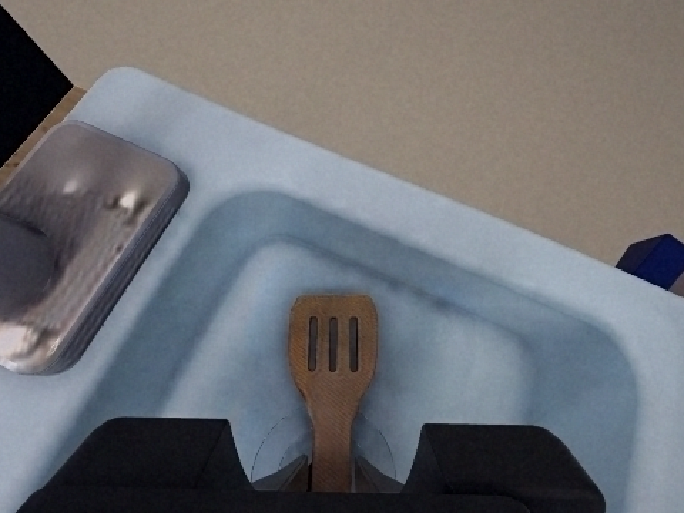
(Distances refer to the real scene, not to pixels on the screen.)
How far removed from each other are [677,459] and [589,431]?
0.023 metres

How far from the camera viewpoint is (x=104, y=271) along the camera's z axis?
10.2 centimetres

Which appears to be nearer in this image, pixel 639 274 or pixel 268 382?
pixel 268 382

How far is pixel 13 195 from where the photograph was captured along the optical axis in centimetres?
10.6

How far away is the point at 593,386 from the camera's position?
0.132 m

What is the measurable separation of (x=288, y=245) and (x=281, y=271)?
0.049ft

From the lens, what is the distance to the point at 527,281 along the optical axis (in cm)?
12.1

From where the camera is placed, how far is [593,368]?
0.436 feet

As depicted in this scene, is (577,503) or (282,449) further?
(282,449)

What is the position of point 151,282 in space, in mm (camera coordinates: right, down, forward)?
(-67, 9, 112)

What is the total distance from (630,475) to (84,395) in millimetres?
179

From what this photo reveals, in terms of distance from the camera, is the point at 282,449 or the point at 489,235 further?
the point at 282,449

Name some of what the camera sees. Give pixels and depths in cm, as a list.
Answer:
- brown wooden slotted spatula (324, 395): 14.8 cm

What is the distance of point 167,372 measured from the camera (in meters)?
0.145

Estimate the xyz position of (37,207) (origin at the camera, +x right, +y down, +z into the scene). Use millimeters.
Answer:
(-103, -17, 106)

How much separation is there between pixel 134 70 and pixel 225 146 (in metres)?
0.055

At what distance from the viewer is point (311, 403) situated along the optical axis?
0.147m

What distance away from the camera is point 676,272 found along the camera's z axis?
7.07 inches
